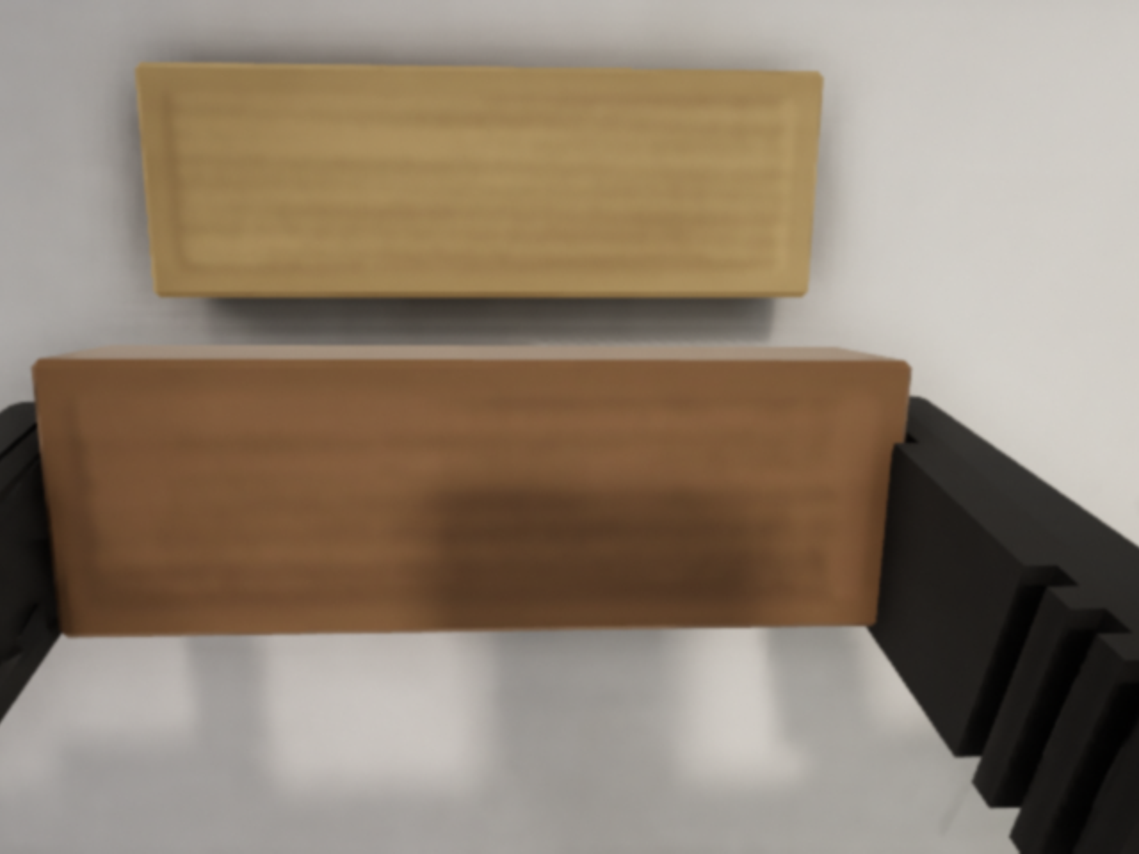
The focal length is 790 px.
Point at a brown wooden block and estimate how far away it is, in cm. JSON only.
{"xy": [586, 438], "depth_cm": 6.0}
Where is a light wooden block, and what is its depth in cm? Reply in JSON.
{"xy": [687, 209], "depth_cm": 7.9}
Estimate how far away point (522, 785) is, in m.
0.106
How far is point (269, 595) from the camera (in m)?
0.061
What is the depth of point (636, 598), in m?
0.063
